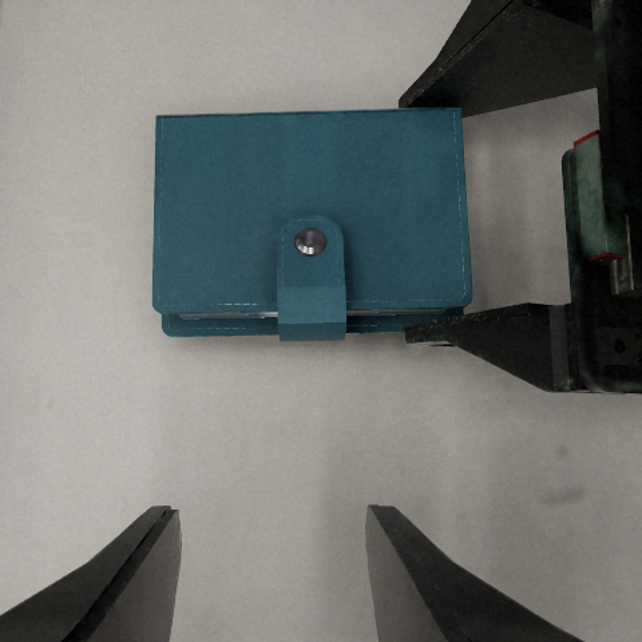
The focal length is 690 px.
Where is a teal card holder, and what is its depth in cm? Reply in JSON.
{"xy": [336, 205], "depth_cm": 23.5}
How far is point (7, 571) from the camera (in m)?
0.253
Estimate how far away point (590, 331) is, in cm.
16.1
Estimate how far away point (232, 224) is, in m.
0.235
